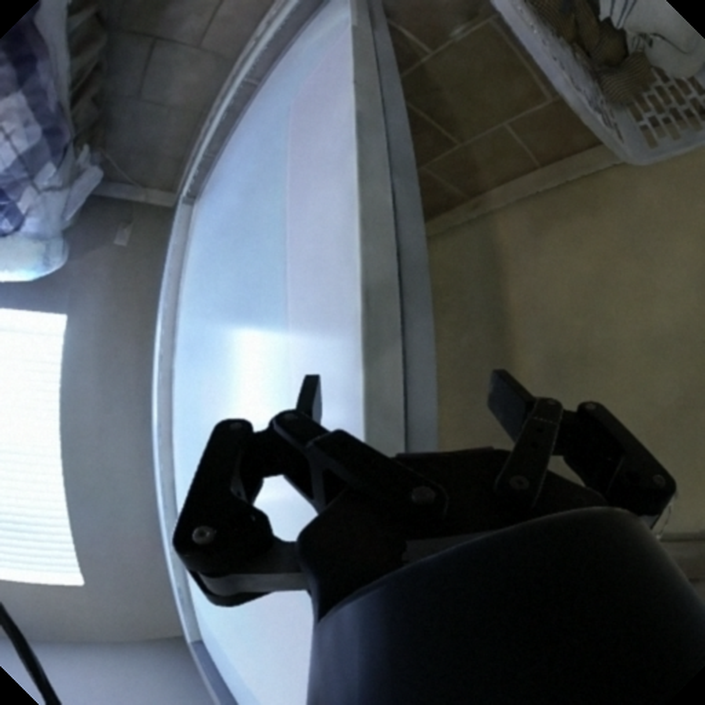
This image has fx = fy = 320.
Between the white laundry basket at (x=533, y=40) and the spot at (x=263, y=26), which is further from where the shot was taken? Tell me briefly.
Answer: I'd go with the spot at (x=263, y=26).
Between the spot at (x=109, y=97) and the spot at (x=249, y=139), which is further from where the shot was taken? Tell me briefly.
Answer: I'd go with the spot at (x=109, y=97).
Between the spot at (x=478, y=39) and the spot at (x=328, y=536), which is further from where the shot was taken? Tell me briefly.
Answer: I'd go with the spot at (x=478, y=39).
